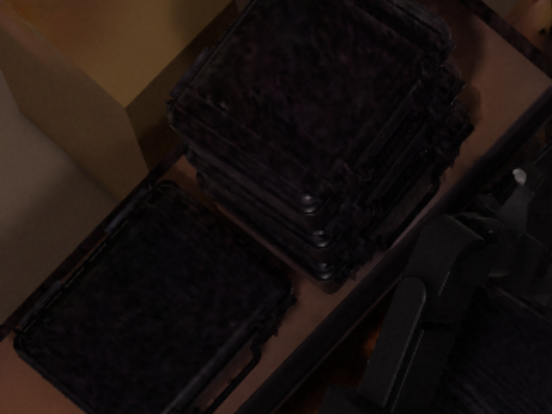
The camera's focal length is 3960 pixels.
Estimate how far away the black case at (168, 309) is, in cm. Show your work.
True size ≈ 27.1 cm
Endpoints: (78, 408), (237, 234)
Size in pixels = √((237 - 78)² + (408 - 234)²) = 236 px
Distance = focal length · true size / size in pixels = 3960 · 27.1 / 236 = 454.7 cm
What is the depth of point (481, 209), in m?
4.391
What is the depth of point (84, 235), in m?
5.614
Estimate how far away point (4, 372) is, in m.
4.677
